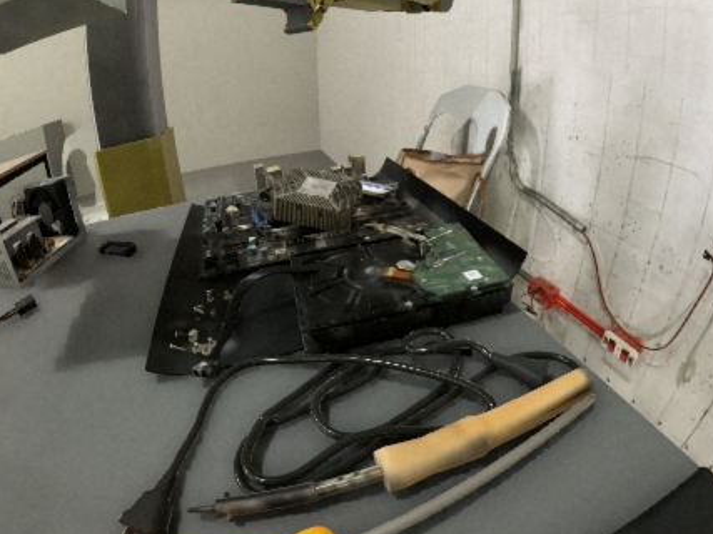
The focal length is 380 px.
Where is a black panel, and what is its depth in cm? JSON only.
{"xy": [184, 279], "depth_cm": 28.8}
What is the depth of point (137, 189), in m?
0.562
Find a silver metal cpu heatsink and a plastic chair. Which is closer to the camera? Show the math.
Silver metal cpu heatsink: at (319, 202), depth ≈ 32.7 cm
Plastic chair: at (465, 100), depth ≈ 124.2 cm
Comparison: 32.7 < 124.2
Closer: silver metal cpu heatsink
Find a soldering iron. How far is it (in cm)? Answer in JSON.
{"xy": [563, 396], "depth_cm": 17.0}
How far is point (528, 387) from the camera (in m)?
0.192
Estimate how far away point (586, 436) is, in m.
0.163
